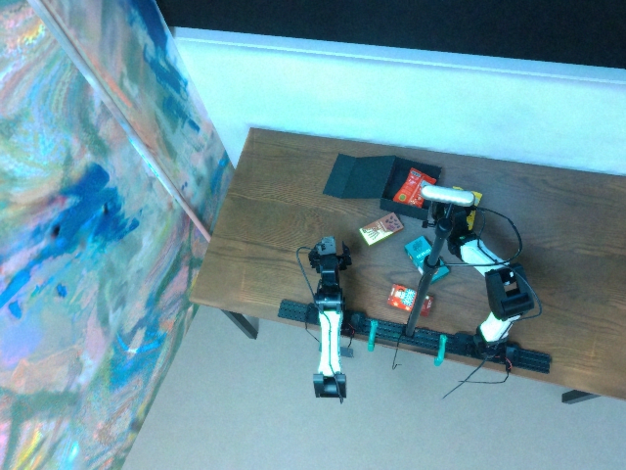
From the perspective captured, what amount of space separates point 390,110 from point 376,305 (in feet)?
2.53

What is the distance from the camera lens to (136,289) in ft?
6.27

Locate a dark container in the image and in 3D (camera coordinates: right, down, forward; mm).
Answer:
(355, 182), at (168, -207, 1849)

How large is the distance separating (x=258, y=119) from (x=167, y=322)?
1.05 m

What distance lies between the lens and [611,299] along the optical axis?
5.149 feet

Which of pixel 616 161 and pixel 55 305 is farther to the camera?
pixel 616 161

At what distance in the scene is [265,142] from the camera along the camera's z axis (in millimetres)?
2009

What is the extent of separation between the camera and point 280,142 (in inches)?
78.74

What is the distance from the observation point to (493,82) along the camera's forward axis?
1.59 meters

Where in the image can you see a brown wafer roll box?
(379,233)

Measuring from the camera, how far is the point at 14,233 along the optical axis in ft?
4.21

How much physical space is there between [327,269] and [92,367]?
1.04 meters

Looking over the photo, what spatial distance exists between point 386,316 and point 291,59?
995 millimetres

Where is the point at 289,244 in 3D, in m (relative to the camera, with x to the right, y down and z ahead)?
(-0.092, 0.036, 1.789)

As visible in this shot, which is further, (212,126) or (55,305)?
(212,126)

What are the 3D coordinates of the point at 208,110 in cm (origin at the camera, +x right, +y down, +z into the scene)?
(-47.8, -57.2, 214.9)

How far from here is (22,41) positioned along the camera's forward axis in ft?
3.78

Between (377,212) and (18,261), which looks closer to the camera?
(18,261)

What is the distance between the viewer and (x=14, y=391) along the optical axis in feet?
4.73
